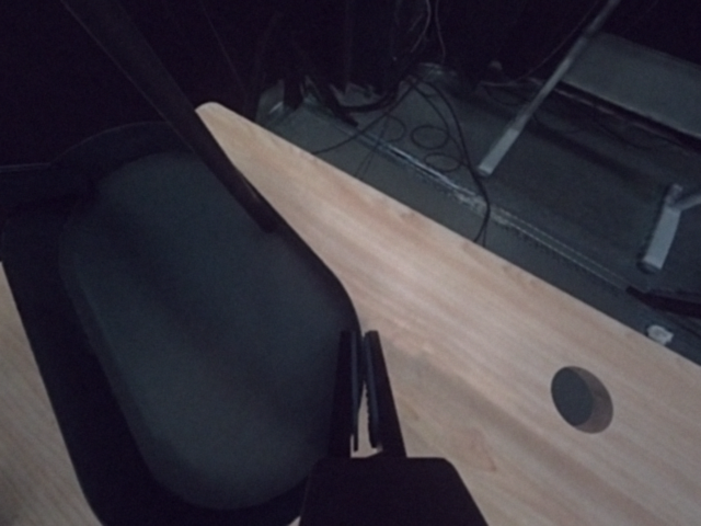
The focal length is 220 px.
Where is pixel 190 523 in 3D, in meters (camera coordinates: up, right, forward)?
(-0.131, -0.081, 0.110)

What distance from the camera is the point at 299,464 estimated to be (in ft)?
0.415

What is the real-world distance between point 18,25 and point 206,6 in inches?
23.30

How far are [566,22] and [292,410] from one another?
189.3 cm

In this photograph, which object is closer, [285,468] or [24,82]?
[285,468]

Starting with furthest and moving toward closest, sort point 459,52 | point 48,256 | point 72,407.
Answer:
point 459,52, point 48,256, point 72,407

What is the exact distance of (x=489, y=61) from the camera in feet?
3.363

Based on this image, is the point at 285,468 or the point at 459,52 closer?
the point at 285,468

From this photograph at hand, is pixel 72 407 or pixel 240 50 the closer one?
pixel 72 407

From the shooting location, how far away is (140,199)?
19.1 cm

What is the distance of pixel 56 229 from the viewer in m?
0.178

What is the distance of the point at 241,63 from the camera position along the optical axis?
3.587ft

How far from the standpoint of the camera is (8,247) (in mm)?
148

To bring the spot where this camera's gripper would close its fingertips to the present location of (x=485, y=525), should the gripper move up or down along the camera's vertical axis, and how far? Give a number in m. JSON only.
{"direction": "up", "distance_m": 0.019}

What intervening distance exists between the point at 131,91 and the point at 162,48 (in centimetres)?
20.1

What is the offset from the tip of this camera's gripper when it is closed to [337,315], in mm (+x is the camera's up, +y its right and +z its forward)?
(13, -14, 20)

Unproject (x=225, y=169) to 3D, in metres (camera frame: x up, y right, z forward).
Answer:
(0.048, -0.064, 0.112)

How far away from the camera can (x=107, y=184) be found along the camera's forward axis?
0.197 metres

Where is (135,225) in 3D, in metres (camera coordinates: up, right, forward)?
(0.031, -0.179, 0.183)

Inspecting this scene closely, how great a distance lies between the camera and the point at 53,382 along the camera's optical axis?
119mm

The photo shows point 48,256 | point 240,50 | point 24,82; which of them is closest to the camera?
point 48,256

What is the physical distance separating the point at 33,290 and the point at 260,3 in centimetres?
149.6

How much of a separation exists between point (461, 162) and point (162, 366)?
1.226 m

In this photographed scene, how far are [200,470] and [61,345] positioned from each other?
0.115 metres

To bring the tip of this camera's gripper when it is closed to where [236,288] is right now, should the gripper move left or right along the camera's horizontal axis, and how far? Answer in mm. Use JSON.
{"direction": "left", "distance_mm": 90}

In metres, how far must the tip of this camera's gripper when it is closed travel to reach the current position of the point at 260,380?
0.069

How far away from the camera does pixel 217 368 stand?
0.144 meters
